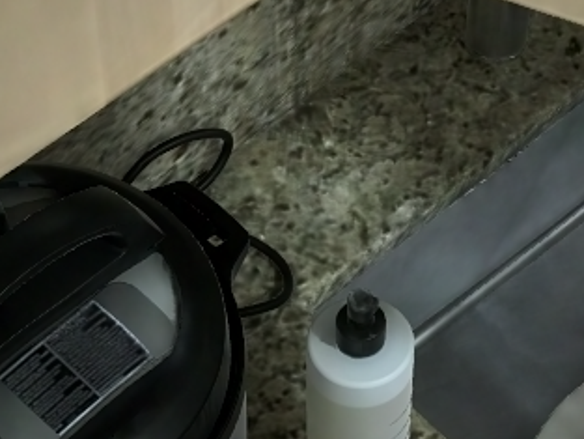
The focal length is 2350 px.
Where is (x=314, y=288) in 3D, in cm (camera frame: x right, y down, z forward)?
(1.5, 4.5, 154.0)

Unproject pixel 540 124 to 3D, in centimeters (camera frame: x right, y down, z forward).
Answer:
(17.2, -6.6, 162.3)

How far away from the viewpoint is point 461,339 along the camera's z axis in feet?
5.580

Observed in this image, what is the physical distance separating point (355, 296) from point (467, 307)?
453 mm

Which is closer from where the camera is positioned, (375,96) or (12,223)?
(12,223)

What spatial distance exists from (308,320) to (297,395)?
0.057 metres

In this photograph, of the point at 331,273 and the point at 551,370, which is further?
the point at 551,370

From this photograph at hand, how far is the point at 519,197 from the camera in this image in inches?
65.88

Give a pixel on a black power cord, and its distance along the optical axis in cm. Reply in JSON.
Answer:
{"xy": [133, 170], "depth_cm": 151.8}

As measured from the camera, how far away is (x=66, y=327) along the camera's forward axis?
4.071ft

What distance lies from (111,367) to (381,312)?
0.521ft

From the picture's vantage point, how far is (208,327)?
1250 mm

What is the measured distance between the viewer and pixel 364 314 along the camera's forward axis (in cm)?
127.1

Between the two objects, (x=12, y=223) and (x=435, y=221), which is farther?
(x=435, y=221)

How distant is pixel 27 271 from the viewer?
1.201m

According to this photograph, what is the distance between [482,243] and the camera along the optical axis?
66.11 inches

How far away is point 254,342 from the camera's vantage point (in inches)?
59.68

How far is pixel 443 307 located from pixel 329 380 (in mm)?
420
